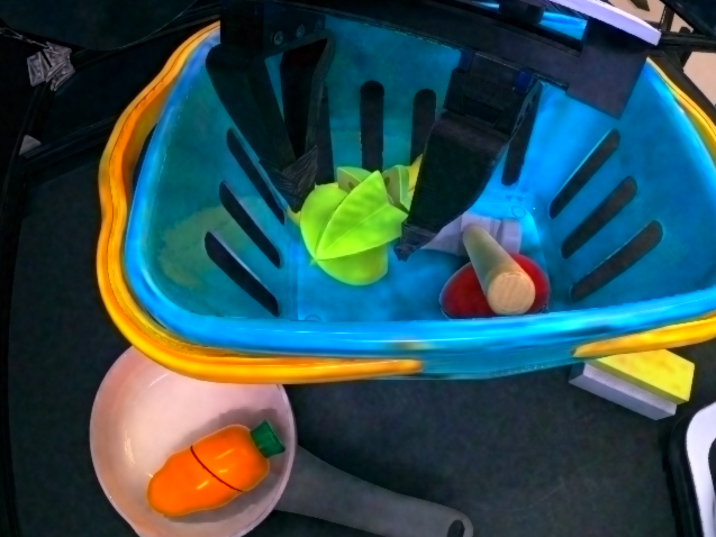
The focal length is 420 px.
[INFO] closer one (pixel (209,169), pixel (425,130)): pixel (209,169)
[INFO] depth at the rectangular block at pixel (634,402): 20.3 cm
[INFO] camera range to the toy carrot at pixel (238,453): 18.1 cm
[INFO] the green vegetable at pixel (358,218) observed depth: 16.4 cm
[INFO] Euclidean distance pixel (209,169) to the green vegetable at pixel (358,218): 7.4 cm
